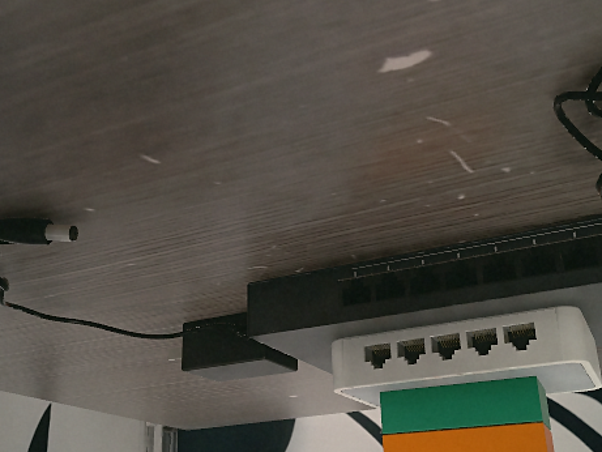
How far does the camera sit from the orange green block at (428, 416)? Answer in a sentence. Measured from the camera, the orange green block at (428, 416) is 29.2 centimeters away.
Which is nearer to the camera, would you say: the black flat box at (534, 274) or the spot at (522, 76)? Answer in a sentence. Looking at the black flat box at (534, 274) and the spot at (522, 76), what sits nearer the lens is the spot at (522, 76).
Check whether the distance from the camera to the white network switch at (470, 350) is below 10 centimeters. Reply YES or NO. NO
How far is the white network switch at (470, 350) from the spot at (73, 207)? Answer in a sentence. From the white network switch at (470, 350) to the spot at (73, 207) it is 15.5 centimeters.
Which has the lower depth value, the spot at (324, 366) or the spot at (346, 84)? Answer in a sentence. Looking at the spot at (324, 366) and the spot at (346, 84), the camera sits closer to the spot at (346, 84).
What is the distance between the camera and the spot at (73, 207)? Answer in a sentence. The distance between the lens and the spot at (73, 207) is 24.1 centimeters.
